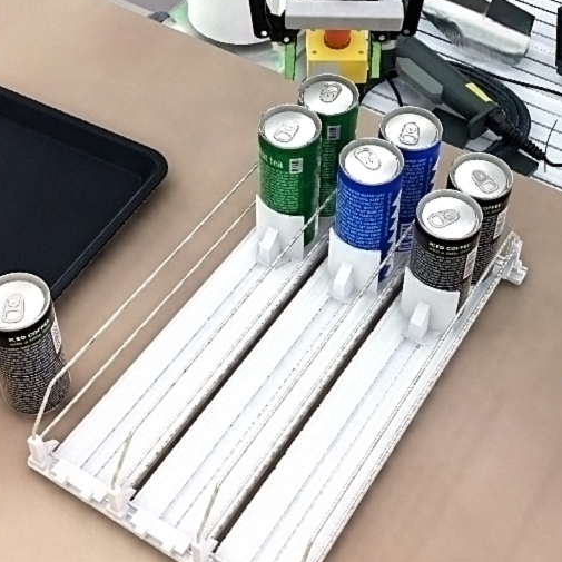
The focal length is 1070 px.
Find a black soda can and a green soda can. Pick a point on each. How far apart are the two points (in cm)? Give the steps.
Black soda can: at (433, 250), depth ≈ 83.9 cm
Green soda can: at (289, 164), depth ≈ 87.9 cm
Gap in the image plane ≈ 13.2 cm
Depth gap = 87.9 - 83.9 = 4.0 cm
Straight-line distance = √(gap in the image plane² + depth gap²) = √(13.2² + 4.0²) = 13.8 cm
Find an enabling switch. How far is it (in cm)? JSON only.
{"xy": [485, 116], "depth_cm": 128.0}
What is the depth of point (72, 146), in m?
1.06
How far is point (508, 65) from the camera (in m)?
1.41
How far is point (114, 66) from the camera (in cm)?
115.4
